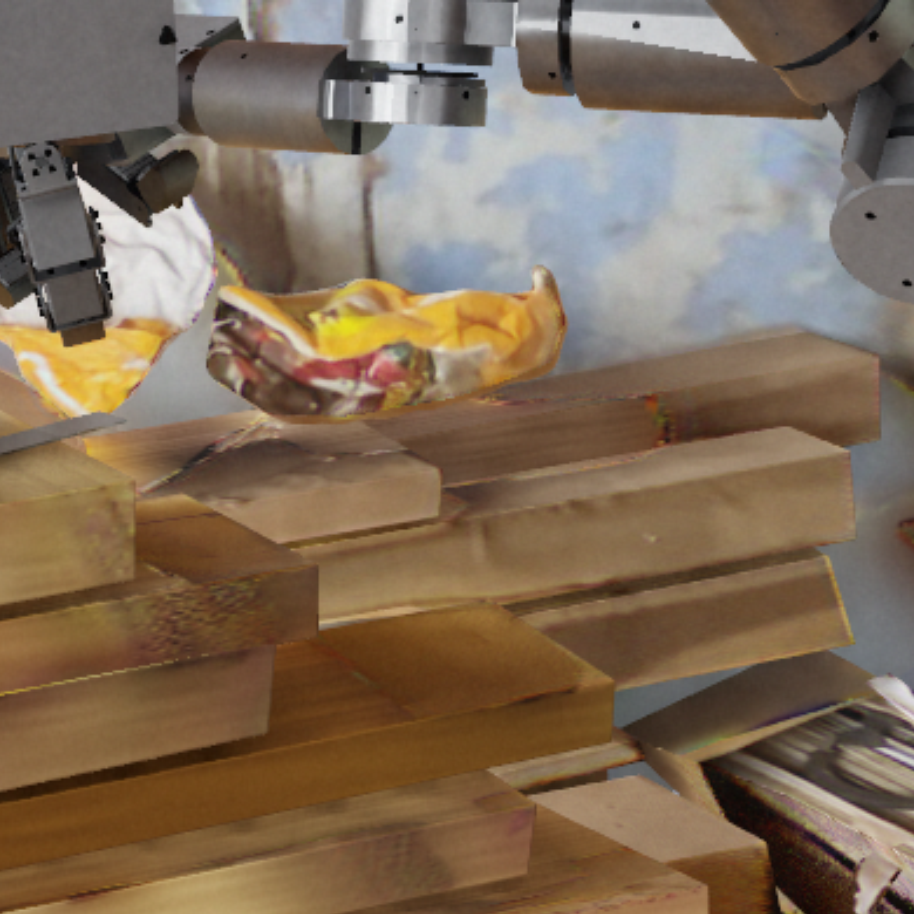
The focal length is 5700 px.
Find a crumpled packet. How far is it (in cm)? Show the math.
Location: (315, 338)
Endpoints: (206, 360), (564, 336)
Span in pixels = sqrt((564 - 206)^2 + (360 - 336)^2) = 359 px
Real span: about 24.7 cm
Depth = focal length * real span / span in pixels = 5700 * 24.7 / 359 = 392.2 cm
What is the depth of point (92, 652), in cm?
276.5
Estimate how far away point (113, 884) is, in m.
2.81
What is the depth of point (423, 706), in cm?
289.8
